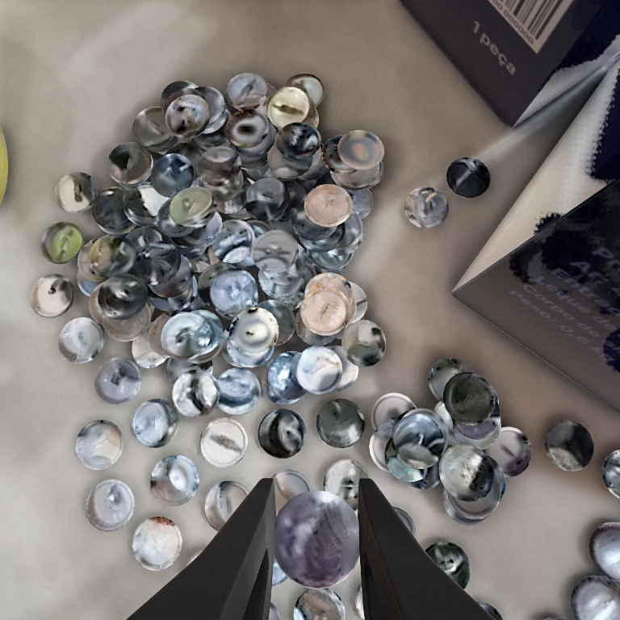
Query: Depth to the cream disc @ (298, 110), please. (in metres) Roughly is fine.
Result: Maybe 0.20 m.
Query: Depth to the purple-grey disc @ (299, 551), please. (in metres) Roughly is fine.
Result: Maybe 0.10 m.
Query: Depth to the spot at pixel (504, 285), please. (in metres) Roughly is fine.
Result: Maybe 0.15 m.
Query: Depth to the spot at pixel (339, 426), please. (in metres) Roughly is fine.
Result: Maybe 0.18 m.
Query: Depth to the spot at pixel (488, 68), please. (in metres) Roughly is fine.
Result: Maybe 0.19 m.
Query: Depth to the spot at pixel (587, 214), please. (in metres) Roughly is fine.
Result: Maybe 0.10 m.
